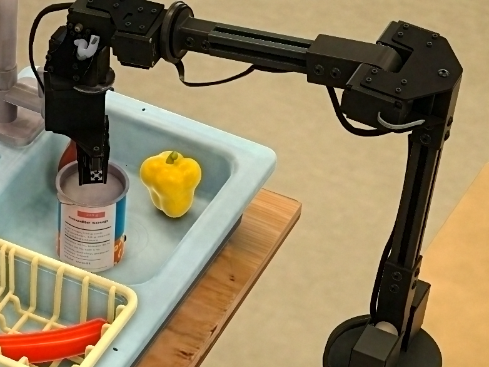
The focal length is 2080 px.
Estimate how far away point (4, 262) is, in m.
1.82
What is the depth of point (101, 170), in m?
1.75
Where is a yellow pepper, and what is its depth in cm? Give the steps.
Location: (177, 189)
Opposite edges: (140, 169), (193, 193)
Size in the image = √((193 - 140)² + (193 - 169)²) = 58 px
Physical size ≈ 5.5 cm
Distance from the camera = focal length · physical size / size in the image = 2080 · 5.5 / 58 = 197.2 cm
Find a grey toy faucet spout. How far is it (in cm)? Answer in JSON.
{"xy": [5, 43], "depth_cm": 187.4}
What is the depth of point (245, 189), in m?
1.90
